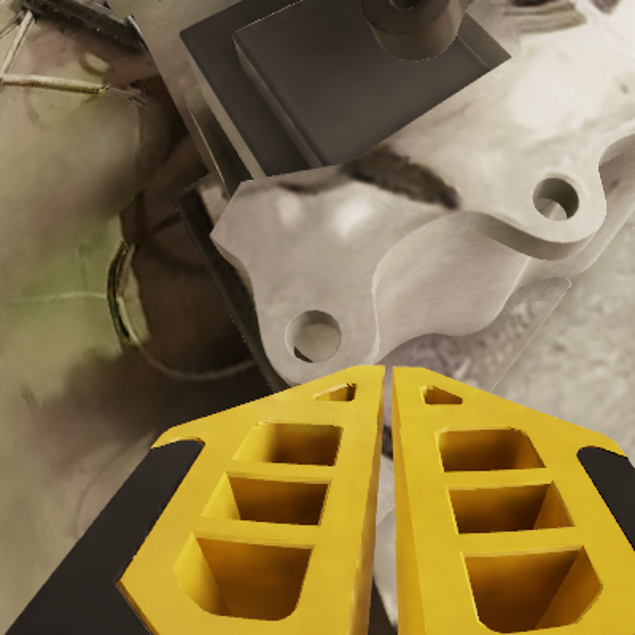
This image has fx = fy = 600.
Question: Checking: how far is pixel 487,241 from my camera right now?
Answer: 6.8 inches

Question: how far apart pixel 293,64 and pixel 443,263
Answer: 3.2 inches

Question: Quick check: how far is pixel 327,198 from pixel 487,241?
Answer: 2.1 inches

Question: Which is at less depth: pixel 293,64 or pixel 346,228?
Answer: Pixel 346,228

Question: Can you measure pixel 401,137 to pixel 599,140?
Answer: 2.2 inches

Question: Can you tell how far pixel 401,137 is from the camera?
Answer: 6.1 inches

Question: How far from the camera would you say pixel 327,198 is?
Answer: 6.0 inches

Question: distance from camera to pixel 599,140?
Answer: 5.9 inches

